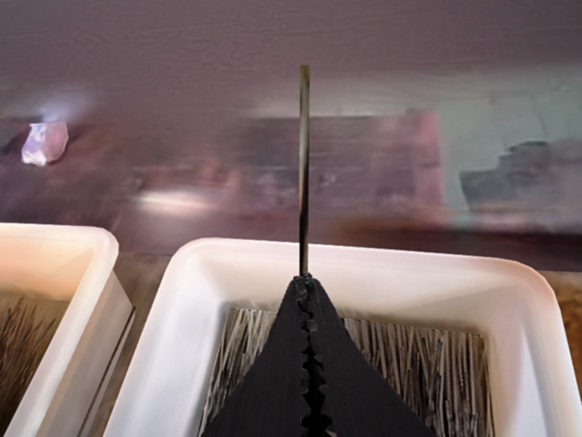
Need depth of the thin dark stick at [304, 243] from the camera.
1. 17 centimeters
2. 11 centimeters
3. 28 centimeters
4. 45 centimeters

2.

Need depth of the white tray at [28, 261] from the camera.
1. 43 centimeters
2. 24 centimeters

1.

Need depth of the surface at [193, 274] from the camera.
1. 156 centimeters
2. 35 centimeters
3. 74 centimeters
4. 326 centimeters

2.

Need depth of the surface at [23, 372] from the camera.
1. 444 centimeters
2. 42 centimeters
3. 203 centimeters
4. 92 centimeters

2.

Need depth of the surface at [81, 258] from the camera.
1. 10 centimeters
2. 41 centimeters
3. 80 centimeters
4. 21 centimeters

2.

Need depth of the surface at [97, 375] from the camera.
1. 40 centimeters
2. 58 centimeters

1.

